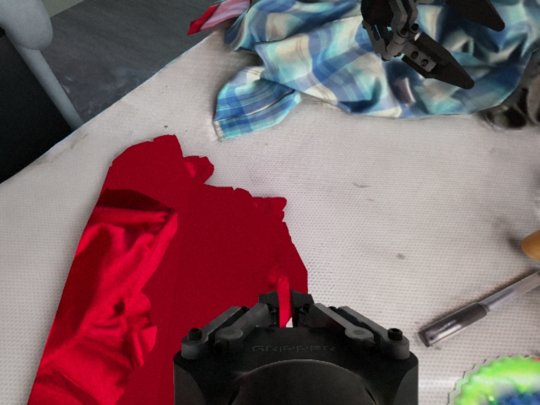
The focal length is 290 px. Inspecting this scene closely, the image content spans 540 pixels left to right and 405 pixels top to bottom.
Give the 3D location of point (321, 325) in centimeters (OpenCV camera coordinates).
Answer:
(2.5, 5.8, 13.9)

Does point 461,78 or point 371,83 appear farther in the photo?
point 371,83

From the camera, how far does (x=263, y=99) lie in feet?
1.307

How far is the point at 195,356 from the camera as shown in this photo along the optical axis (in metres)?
0.108

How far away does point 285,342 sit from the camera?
0.401ft

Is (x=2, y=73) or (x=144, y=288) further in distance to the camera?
(x=2, y=73)

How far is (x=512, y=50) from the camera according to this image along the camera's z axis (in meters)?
0.365

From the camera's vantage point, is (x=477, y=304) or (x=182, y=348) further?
(x=477, y=304)

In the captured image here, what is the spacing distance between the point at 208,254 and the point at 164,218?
0.069 m

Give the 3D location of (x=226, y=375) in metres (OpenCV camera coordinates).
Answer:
(-0.015, 0.059, 0.099)

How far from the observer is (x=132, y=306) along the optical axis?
0.256 meters

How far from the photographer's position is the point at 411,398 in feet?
0.340

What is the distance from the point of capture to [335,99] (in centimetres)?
38.8

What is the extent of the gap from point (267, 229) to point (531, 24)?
42.7 cm

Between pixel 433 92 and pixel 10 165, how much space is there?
23.03 inches

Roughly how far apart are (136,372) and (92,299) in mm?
74

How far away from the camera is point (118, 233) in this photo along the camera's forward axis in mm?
289
